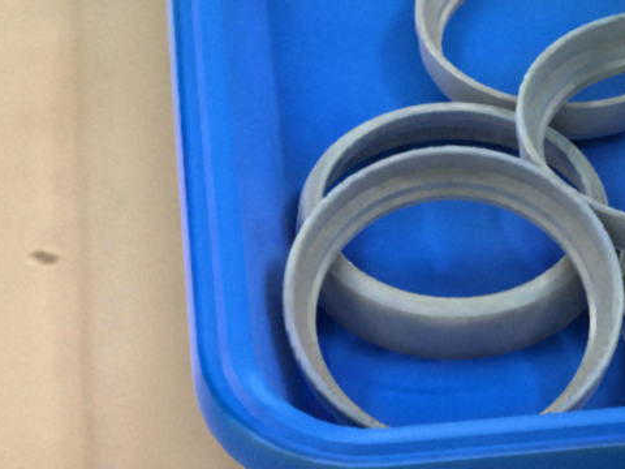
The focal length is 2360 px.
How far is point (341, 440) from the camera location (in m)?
0.382

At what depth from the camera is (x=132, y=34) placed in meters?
0.500

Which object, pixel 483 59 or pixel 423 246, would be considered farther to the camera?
pixel 483 59

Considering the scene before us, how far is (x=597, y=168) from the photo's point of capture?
1.515 feet

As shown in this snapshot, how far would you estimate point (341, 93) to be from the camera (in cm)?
48.0

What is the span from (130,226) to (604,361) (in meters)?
0.104

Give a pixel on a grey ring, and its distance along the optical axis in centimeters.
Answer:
(569, 119), 46.0 centimeters

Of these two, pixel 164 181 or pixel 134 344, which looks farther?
pixel 164 181

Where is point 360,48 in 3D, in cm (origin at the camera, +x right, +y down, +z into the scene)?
(1.0, -3.8, 48.9)

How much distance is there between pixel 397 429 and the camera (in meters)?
0.385

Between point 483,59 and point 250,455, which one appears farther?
point 483,59

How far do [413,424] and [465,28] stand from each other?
10.8cm

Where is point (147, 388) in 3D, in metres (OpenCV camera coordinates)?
(-0.030, 0.028, 0.431)

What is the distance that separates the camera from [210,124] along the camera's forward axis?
436mm

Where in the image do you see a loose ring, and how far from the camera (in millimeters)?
(516, 318), 424 millimeters

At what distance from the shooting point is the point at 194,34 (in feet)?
1.493

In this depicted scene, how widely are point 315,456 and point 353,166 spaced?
98 mm

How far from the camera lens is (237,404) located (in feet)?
1.278

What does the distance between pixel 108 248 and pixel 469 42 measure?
0.295ft
